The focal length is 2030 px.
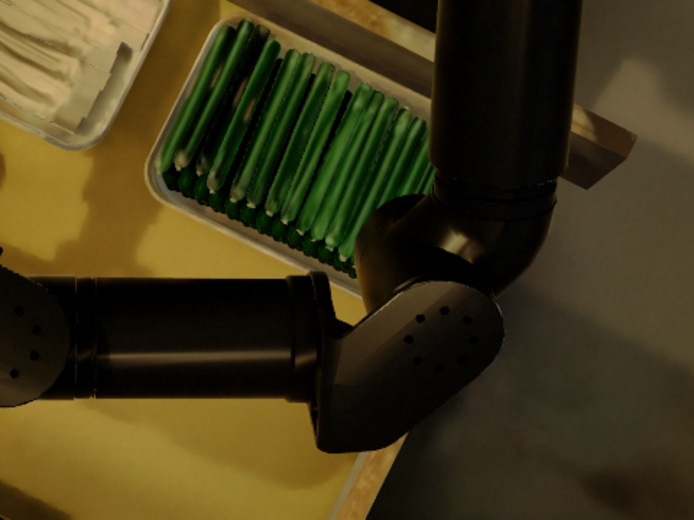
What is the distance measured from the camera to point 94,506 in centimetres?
152.3

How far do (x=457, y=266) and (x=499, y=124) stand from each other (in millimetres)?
89

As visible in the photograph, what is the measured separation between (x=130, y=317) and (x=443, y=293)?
7.43 inches

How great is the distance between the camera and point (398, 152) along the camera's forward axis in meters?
1.48

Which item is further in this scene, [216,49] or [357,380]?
[216,49]

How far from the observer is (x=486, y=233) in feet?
3.95

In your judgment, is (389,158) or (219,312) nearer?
(219,312)

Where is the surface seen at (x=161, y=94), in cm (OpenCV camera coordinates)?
(-14.2, -12.6, 155.2)

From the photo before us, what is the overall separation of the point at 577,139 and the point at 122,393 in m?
0.40

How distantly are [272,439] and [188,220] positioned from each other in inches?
7.02

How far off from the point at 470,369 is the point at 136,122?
0.45m

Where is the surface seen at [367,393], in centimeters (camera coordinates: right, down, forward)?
(1.2, 7.9, 120.0)

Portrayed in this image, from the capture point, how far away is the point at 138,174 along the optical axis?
154.6 centimetres

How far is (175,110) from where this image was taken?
58.17 inches

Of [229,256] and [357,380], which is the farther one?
[229,256]

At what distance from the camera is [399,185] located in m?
1.47

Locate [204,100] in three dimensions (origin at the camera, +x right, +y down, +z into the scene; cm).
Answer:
(-10.3, -11.6, 147.1)

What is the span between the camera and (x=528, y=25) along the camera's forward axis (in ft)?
3.74

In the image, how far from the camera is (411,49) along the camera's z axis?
1414mm

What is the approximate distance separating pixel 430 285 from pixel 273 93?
348mm

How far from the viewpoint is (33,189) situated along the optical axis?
154.2cm
